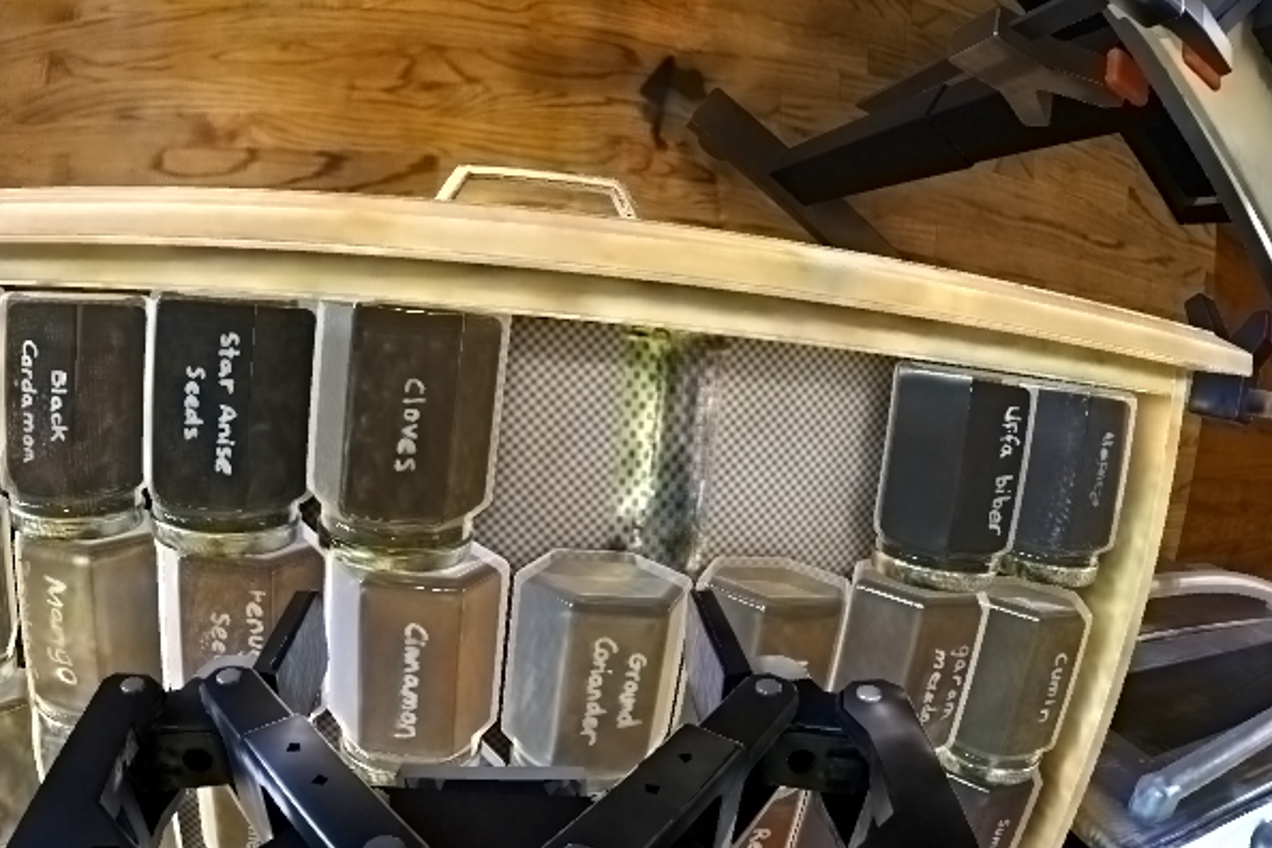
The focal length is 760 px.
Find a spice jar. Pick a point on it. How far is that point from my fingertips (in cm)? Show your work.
Where the fingertips would meet: at (505, 604), depth ≈ 18.8 cm
Spice jar: at (405, 420), depth ≈ 27.0 cm
Ahead = object depth - fingertip depth = 27.0 - 18.8 = 8.2 cm
Right of the fingertips ≈ -3.8 cm
Down from the fingertips ≈ -4.6 cm
Distance = √(ahead² + right² + down²) = √(8.2² + (-3.8)² + (-4.6)²) = 10.1 cm
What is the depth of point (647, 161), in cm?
108.5
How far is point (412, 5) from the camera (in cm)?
102.5
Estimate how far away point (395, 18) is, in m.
1.026
